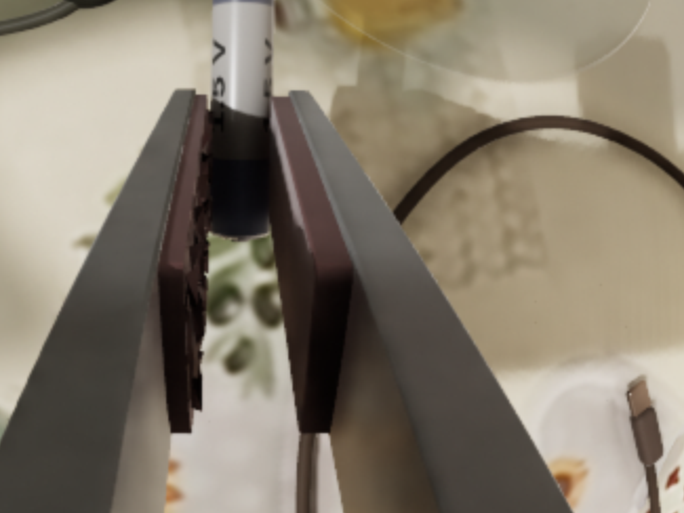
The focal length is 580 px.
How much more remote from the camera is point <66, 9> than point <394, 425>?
Subtracting the depth of point <394, 425> from that of point <66, 9> gives 8.2 centimetres.

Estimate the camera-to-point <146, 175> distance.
From the viewpoint of this photo, point <146, 175> is 5.6 centimetres away.

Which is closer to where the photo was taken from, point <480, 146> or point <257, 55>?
Comparing point <480, 146> and point <257, 55>, the smaller distance from the camera belongs to point <257, 55>.

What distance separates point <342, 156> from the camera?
The distance between the lens and point <342, 156> is 6.6 centimetres.

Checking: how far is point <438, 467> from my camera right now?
The z-distance from the camera to point <438, 467> is 2.8 centimetres.

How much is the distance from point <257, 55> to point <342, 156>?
The actual distance between point <257, 55> and point <342, 156> is close to 3.1 centimetres.

